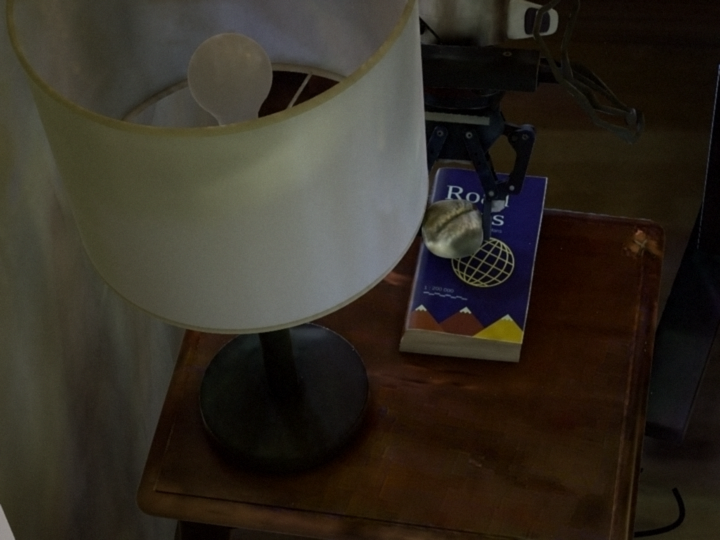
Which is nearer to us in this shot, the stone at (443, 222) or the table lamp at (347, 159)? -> Comparing the stone at (443, 222) with the table lamp at (347, 159), the nearer to the camera is the table lamp.
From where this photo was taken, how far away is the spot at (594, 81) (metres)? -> The distance from the camera to the spot at (594, 81) is 1.50 metres.
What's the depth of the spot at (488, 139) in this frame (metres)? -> From the lens, the spot at (488, 139) is about 1.57 metres away.
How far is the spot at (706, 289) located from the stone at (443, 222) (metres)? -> The estimated distance from the stone at (443, 222) to the spot at (706, 289) is 0.66 metres.
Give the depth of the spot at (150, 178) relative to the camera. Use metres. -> The distance from the camera to the spot at (150, 178) comes out to 1.16 metres.
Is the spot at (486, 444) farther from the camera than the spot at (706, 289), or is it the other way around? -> Comparing the spot at (486, 444) with the spot at (706, 289), the object at greater depth is the spot at (706, 289).
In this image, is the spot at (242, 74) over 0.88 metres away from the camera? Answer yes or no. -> yes
